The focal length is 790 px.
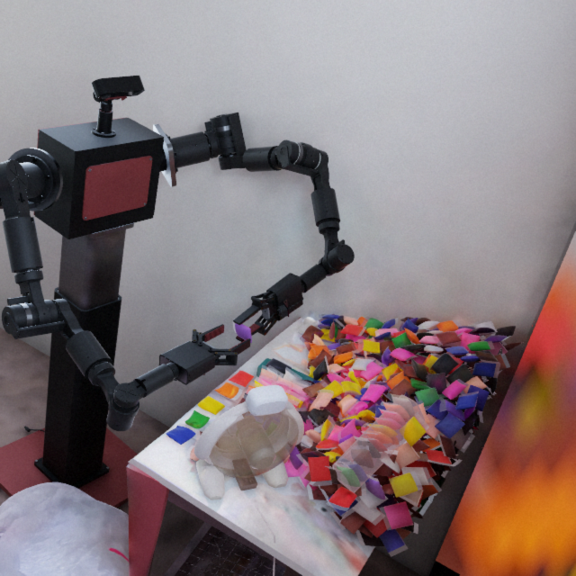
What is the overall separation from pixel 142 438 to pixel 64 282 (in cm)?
90.9

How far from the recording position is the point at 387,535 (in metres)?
1.829

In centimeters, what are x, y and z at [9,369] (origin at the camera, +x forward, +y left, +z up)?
(330.6, 116.2, -34.0)

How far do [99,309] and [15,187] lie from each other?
65.7 centimetres

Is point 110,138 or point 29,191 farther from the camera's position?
point 110,138

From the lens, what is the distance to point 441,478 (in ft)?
6.577

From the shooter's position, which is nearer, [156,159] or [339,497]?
[339,497]

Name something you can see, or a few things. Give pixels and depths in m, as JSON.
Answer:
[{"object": "brown bag", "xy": [353, 522], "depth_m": 1.826}, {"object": "red bag", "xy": [342, 497], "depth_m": 1.801}, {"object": "white desk fan", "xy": [234, 437], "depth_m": 1.776}]

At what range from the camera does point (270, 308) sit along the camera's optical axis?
6.877 ft

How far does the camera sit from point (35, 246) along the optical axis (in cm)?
187.6

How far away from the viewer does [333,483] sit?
188.8cm

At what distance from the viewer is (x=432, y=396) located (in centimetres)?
202.8

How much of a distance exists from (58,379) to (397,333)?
112.0 centimetres

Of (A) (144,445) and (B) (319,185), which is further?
(A) (144,445)

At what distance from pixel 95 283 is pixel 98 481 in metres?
0.828

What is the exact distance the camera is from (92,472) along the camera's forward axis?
9.277ft

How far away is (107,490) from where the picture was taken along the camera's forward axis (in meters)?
2.800

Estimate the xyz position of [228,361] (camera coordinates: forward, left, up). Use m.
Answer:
(1.932, 0.146, -0.179)
